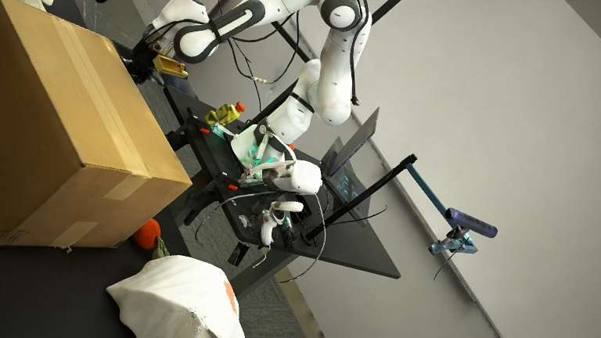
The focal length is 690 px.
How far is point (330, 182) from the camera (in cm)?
226.9
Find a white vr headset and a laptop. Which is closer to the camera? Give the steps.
White vr headset: at (292, 181), depth ≈ 195.7 cm
Laptop: at (344, 185), depth ≈ 238.2 cm
Depths: 195.7 < 238.2
Answer: white vr headset
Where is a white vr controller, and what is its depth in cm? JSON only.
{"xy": [275, 216], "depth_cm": 197.4}
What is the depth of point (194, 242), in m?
3.582
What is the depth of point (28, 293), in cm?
135.6
